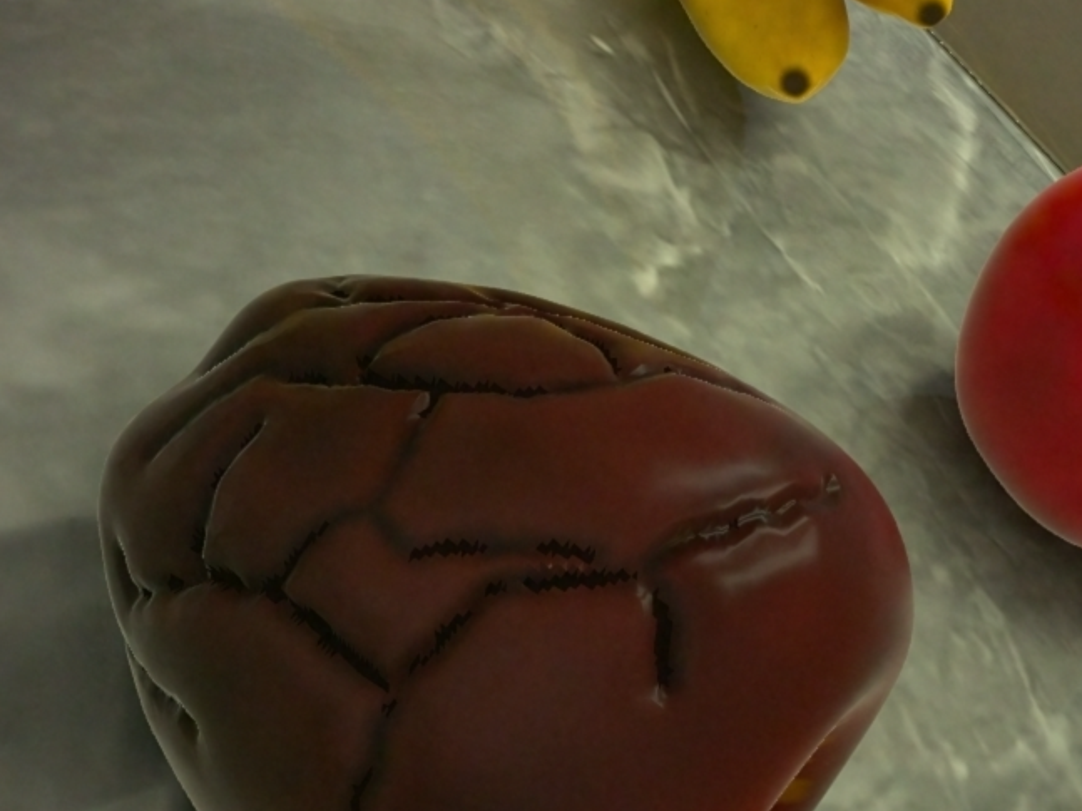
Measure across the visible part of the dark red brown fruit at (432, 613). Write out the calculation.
Real size: about 6.4 cm
Edges: (115, 613), (914, 613)
Apparent size = 914 - 115 = 799 px
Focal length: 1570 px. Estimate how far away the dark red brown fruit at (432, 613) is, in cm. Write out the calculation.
Depth = focal length * real size / apparent size = 1570 * 6.4 / 799 = 12.6 cm
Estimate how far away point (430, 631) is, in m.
0.112
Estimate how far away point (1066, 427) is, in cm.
24.7
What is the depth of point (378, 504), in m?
0.116
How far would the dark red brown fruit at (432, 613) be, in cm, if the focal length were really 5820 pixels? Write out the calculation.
Depth = focal length * real size / apparent size = 5820 * 6.4 / 799 = 46.6 cm
